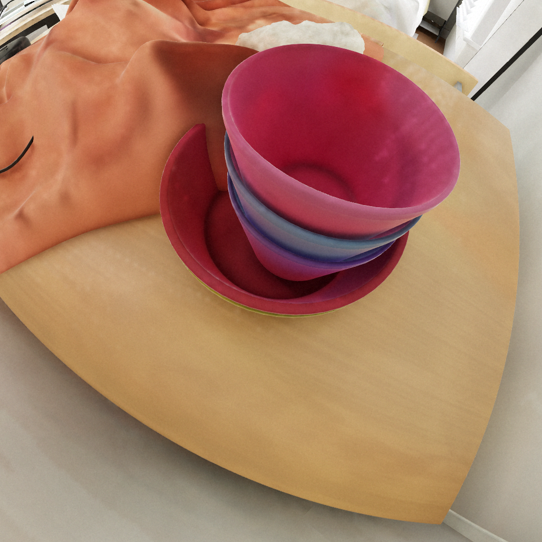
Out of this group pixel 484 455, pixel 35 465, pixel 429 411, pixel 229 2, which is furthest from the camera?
pixel 229 2

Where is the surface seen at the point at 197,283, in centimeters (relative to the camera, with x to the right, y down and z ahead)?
(-4.3, 0.8, 16.2)

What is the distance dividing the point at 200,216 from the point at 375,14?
1.120 metres

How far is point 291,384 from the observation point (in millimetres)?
150

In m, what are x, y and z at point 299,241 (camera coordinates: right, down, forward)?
(0.008, -0.009, 0.082)

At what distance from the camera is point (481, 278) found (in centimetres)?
18.5

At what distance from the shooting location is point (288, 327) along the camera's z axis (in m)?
0.160

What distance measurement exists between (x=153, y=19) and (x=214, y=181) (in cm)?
21.2

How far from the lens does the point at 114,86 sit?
0.127 meters

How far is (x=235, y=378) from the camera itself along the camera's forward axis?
14.9 cm

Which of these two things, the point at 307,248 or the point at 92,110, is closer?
the point at 307,248

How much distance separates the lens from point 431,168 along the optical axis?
81 mm

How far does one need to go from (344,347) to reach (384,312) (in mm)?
36

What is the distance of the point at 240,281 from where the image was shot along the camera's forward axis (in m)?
0.155

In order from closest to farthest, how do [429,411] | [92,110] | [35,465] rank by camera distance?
[35,465] < [92,110] < [429,411]

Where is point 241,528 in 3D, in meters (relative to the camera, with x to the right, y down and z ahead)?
(-0.017, 0.134, 0.103)

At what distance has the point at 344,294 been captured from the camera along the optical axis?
109 millimetres

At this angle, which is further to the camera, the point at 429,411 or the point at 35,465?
the point at 429,411

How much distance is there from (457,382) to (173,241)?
20.1 cm

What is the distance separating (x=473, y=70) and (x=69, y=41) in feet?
3.232

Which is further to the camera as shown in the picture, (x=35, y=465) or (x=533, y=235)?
(x=533, y=235)

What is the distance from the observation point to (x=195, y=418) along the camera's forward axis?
5.49 inches

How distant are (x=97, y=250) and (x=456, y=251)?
26.4cm
